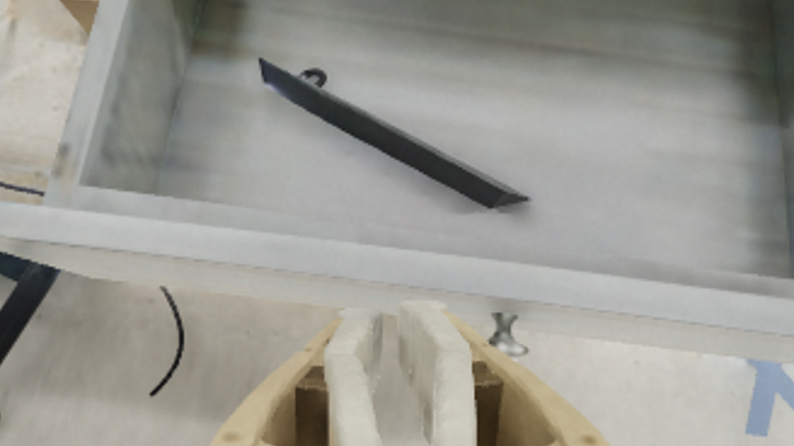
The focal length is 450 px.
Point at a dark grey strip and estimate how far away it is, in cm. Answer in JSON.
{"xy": [374, 134], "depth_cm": 34.0}
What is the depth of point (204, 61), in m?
0.368
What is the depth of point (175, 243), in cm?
21.6
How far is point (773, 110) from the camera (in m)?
0.381
